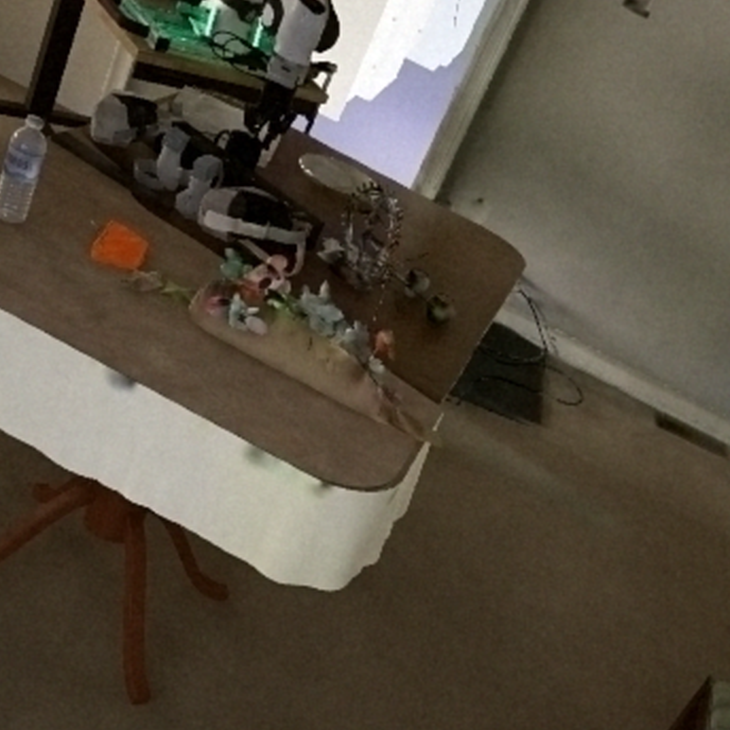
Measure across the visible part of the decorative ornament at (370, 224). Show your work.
Real size: about 21.6 cm
Edges: (343, 279), (388, 190)
Size in pixels = sqrt((388 - 343)^2 + (279 - 190)^2) = 100 px
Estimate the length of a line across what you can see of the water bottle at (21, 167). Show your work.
Real size: about 19.4 cm
Edges: (6, 220), (36, 116)
Size in pixels = sqrt((36 - 6)^2 + (220 - 116)^2) = 108 px
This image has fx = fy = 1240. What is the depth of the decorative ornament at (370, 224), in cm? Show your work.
Depth = focal length * real size / size in pixels = 1240 * 21.6 / 100 = 267.8 cm
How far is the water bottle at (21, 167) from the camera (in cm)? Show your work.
Depth = focal length * real size / size in pixels = 1240 * 19.4 / 108 = 222.7 cm
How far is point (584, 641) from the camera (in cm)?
339.8
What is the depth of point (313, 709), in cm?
272.6
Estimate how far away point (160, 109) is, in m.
2.73
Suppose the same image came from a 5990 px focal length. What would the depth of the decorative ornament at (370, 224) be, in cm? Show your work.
Depth = focal length * real size / size in pixels = 5990 * 21.6 / 100 = 1293.8 cm
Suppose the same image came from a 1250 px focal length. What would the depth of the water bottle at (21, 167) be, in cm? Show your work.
Depth = focal length * real size / size in pixels = 1250 * 19.4 / 108 = 224.5 cm
